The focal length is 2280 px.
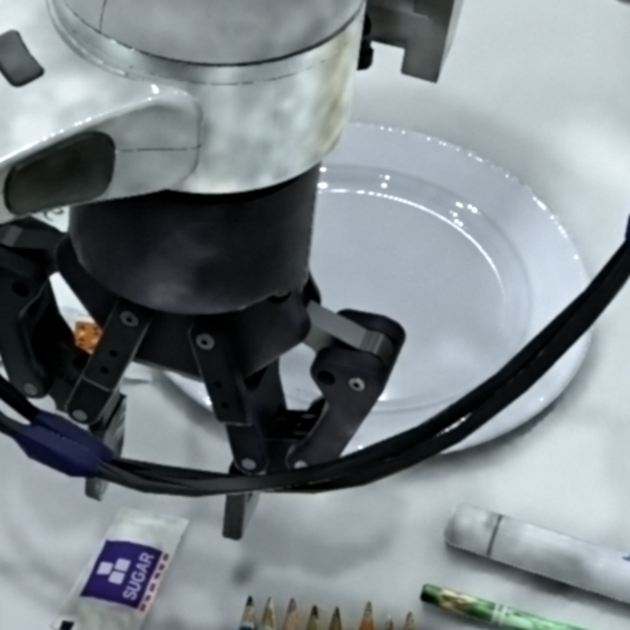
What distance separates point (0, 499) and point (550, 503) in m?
0.206

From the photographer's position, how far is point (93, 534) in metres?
0.826

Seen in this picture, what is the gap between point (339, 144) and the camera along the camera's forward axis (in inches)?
38.42

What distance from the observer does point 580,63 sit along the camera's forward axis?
1045 mm

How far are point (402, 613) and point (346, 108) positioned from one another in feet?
0.780

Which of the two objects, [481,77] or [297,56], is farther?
[481,77]

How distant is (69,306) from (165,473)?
0.809 feet

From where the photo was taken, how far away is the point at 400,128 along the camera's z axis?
100.2cm

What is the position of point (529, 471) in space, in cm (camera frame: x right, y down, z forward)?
(8.2, 5.9, 86.9)

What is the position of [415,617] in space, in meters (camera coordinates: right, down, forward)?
(0.036, 0.108, 0.814)

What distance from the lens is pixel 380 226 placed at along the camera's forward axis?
953 millimetres

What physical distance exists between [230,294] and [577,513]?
237 mm

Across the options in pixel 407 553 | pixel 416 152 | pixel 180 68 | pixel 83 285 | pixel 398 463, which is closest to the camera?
pixel 180 68

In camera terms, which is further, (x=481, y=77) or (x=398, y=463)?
(x=481, y=77)

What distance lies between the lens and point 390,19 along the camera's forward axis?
2.287 ft

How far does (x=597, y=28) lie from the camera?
1064 millimetres

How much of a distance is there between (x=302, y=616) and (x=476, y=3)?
37.2 cm

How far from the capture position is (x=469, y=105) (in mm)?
1017

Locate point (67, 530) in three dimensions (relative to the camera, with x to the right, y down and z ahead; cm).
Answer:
(-9.0, 7.9, 82.6)

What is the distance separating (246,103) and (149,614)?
0.841 feet

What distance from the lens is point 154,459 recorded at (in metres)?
0.854

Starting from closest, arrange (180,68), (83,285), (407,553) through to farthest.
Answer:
(180,68), (83,285), (407,553)

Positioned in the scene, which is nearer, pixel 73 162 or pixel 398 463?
pixel 73 162
